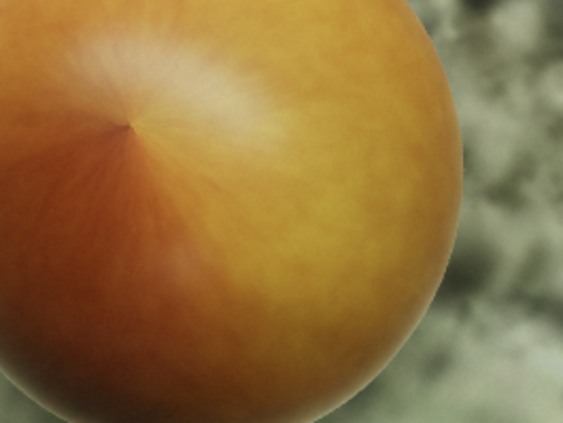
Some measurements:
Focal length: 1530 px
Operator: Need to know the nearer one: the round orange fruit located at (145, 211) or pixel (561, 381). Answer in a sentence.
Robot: Looking at the round orange fruit located at (145, 211) and pixel (561, 381), the camera sits closer to the round orange fruit located at (145, 211).
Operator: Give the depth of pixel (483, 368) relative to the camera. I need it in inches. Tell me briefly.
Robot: Along the camera's viewing axis, pixel (483, 368) is 8.0 in out.
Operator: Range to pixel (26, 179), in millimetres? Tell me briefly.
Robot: Along the camera's viewing axis, pixel (26, 179) is 151 mm out.
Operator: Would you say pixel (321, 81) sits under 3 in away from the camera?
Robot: no
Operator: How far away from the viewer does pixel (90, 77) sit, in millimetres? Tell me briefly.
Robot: Pixel (90, 77) has a depth from the camera of 150 mm.
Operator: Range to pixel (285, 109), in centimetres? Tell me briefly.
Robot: Measured from the camera, pixel (285, 109) is 14.9 cm away.
